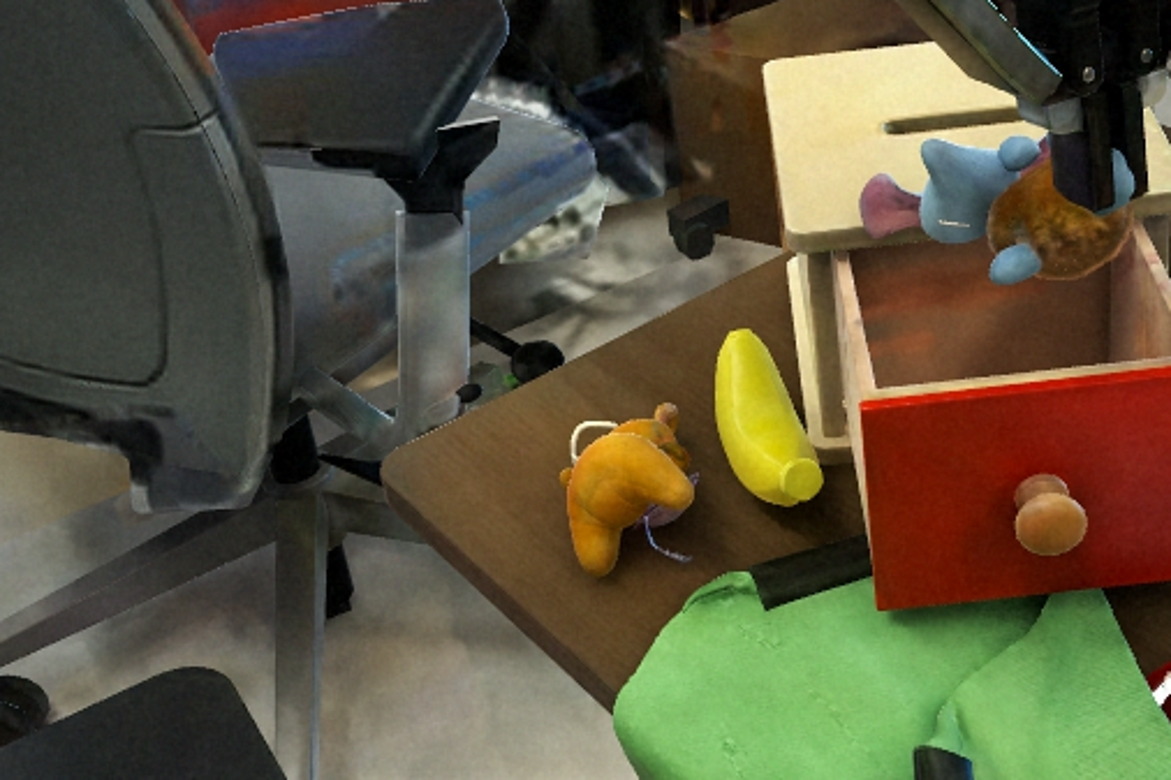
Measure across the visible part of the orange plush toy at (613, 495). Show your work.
Real size ≈ 4.9 cm
Opposite edges: (567, 505), (696, 478)
Apparent size = sqrt((696 - 567)^2 + (505 - 478)^2) = 132 px
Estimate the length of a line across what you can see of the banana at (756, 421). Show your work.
Real size ≈ 3.2 cm
Opposite edges: (720, 439), (793, 405)
Apparent size = sqrt((793 - 720)^2 + (439 - 405)^2) = 81 px
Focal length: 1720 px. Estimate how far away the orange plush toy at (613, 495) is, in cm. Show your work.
Depth = focal length * real size / apparent size = 1720 * 4.9 / 132 = 63.8 cm
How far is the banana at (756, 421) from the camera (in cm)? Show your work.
Depth = focal length * real size / apparent size = 1720 * 3.2 / 81 = 68.0 cm
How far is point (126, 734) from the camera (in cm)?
55.9
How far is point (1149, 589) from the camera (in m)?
0.608
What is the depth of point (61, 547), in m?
1.791
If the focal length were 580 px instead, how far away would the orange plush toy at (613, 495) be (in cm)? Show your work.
Depth = focal length * real size / apparent size = 580 * 4.9 / 132 = 21.5 cm
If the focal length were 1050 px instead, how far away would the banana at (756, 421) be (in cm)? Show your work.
Depth = focal length * real size / apparent size = 1050 * 3.2 / 81 = 41.5 cm
